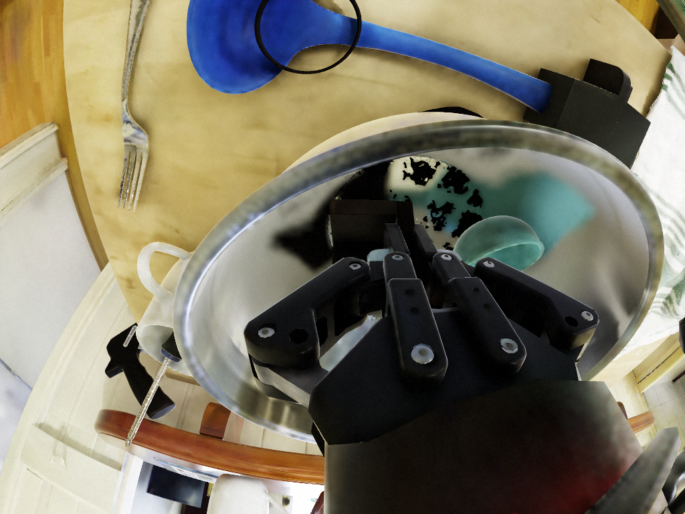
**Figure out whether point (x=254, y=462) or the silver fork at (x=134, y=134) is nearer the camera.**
The silver fork at (x=134, y=134).

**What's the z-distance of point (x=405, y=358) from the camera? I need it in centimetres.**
7.3 centimetres.

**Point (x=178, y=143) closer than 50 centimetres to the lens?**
Yes.

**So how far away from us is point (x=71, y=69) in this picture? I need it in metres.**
0.150 metres.

